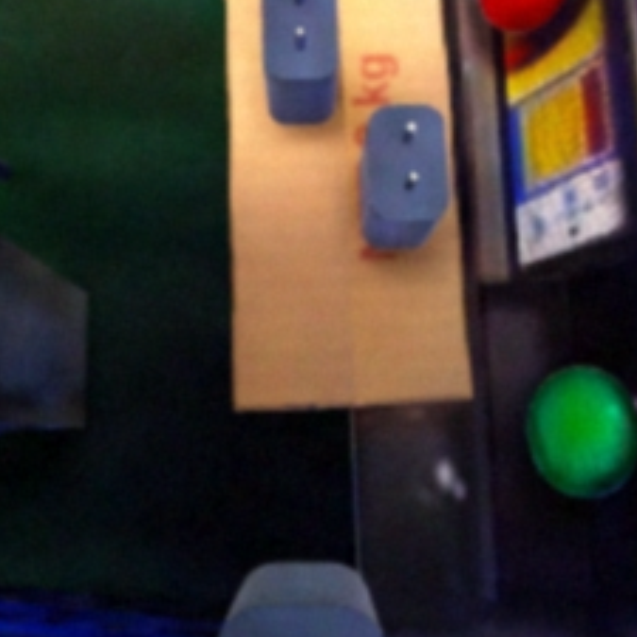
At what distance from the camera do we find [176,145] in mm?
1094

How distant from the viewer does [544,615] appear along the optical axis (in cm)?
34.7

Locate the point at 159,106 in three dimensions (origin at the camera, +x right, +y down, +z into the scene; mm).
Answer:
(-175, -235, 1099)

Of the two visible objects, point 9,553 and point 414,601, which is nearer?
point 414,601

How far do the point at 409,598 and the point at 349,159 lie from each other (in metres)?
0.151

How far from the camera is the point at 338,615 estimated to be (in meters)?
0.143

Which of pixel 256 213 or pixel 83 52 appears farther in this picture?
pixel 83 52

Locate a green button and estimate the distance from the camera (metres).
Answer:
[581,403], 0.302 metres

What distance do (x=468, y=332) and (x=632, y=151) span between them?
0.313ft

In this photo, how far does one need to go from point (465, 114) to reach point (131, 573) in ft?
2.635

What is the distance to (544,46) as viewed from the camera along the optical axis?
0.325m

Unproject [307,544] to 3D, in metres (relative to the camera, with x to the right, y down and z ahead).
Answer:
(-0.012, 0.228, 1.047)

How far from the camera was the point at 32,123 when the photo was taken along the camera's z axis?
43.09 inches

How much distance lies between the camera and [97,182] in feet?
3.569

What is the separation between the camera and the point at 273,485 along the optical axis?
3.457ft

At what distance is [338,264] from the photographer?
35.0cm

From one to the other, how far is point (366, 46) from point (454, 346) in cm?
11.2
